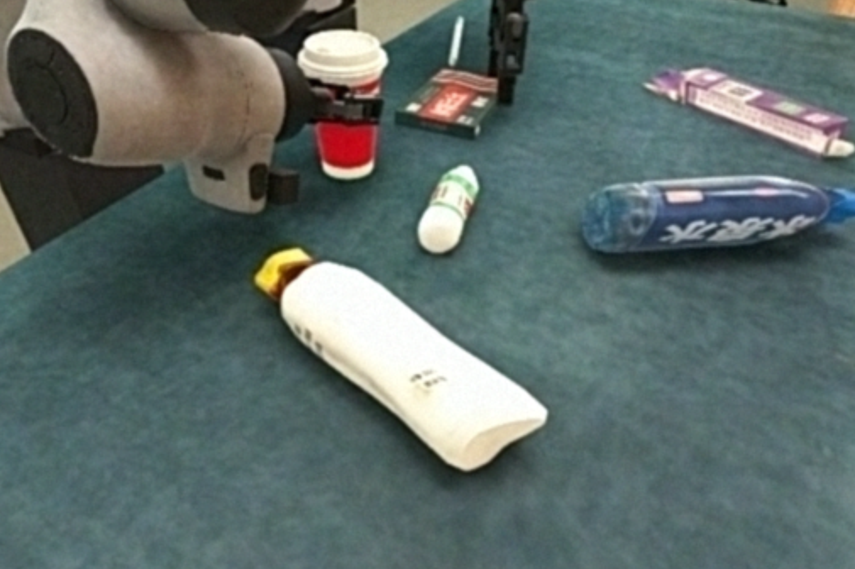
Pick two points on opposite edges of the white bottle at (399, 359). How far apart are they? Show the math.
True size ≈ 6.2 cm
Opposite edges: (372, 396), (427, 323)
Size in the image = √((427 - 372)² + (396 - 323)²) = 91 px
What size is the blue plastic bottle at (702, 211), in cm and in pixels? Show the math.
True size ≈ 21.8 cm
Opposite edges: (580, 219), (832, 204)
Size in the image = √((832 - 580)² + (219 - 204)²) = 252 px
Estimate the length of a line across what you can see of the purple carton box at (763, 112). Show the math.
True size ≈ 27.4 cm
Opposite edges: (656, 74), (852, 145)
Size in the image = √((852 - 656)² + (145 - 74)²) = 208 px
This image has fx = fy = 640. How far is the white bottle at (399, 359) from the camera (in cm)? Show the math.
Distance from the camera = focal length · true size / size in the image = 640 · 6.2 / 91 = 43.6 cm
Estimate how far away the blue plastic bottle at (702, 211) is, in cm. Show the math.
Distance from the camera = focal length · true size / size in the image = 640 · 21.8 / 252 = 55.4 cm
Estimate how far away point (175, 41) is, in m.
0.417
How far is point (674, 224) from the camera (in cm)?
54.9
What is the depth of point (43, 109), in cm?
38.2
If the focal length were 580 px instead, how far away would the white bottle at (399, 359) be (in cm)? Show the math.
Distance from the camera = focal length · true size / size in the image = 580 · 6.2 / 91 = 39.5 cm
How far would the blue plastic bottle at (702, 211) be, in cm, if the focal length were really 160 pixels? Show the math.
Distance from the camera = focal length · true size / size in the image = 160 · 21.8 / 252 = 13.8 cm
